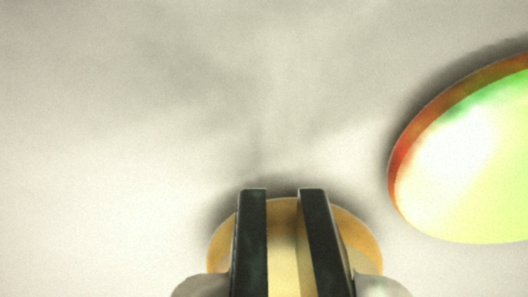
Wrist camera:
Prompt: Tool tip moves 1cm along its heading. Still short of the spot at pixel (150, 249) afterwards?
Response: yes

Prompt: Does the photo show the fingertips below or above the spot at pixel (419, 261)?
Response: above

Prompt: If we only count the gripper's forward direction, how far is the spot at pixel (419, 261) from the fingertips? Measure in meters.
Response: 0.025m

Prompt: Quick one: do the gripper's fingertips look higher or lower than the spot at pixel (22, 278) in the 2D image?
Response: higher

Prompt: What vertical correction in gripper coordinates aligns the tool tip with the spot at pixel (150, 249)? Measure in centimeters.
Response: 3.7cm down

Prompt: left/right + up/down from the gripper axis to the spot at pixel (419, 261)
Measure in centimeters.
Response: 5.8cm to the right / 4.4cm down

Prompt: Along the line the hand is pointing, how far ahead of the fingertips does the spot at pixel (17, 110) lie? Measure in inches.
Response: 0.5in

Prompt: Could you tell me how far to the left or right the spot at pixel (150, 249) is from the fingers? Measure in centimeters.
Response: 5.0cm to the left

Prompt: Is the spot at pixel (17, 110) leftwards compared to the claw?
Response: yes

